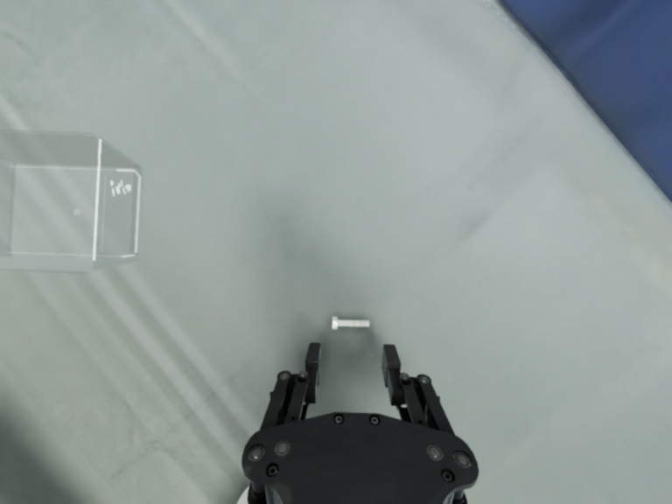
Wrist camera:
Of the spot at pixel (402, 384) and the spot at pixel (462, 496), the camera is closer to the spot at pixel (462, 496).
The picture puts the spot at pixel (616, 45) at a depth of 195mm.
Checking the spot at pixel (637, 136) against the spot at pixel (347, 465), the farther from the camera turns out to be the spot at pixel (637, 136).
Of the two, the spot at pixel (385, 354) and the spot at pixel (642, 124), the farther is the spot at pixel (642, 124).
